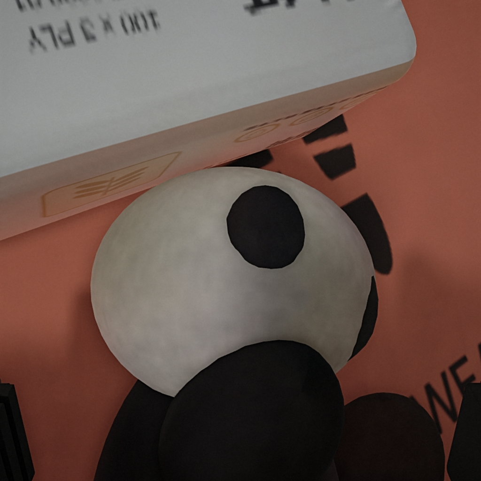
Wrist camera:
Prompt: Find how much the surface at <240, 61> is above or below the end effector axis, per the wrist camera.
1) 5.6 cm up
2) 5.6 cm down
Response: 1)

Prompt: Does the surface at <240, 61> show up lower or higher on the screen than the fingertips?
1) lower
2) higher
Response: 2)

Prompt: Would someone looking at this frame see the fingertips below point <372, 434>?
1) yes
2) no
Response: 2)

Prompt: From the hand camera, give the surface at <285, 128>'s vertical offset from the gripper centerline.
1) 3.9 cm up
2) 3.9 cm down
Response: 1)

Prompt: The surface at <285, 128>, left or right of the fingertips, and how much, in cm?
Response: 0.9 cm right

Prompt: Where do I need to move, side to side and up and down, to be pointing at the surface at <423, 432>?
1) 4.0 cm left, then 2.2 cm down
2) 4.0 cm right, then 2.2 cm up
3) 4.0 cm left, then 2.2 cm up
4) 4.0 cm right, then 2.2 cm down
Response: 4)

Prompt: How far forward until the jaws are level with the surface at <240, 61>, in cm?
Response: 1.2 cm

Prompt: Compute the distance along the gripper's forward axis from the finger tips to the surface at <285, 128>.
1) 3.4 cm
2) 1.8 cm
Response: 1)

